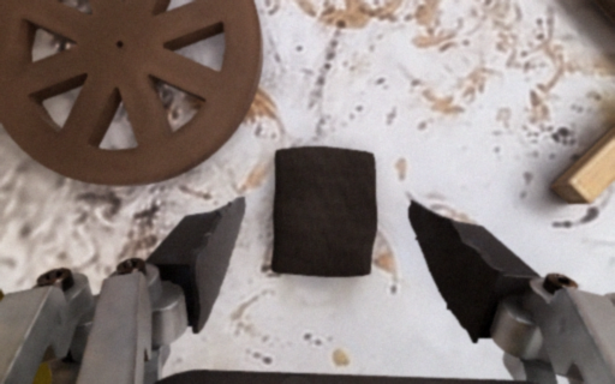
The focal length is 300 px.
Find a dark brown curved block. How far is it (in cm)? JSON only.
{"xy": [342, 201], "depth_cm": 13.1}
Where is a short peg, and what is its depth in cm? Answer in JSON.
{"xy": [591, 173], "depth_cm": 12.8}
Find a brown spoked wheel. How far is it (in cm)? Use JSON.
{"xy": [141, 40], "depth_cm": 13.8}
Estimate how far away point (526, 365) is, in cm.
6.7
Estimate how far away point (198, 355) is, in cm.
13.5
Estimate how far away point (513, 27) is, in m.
0.145
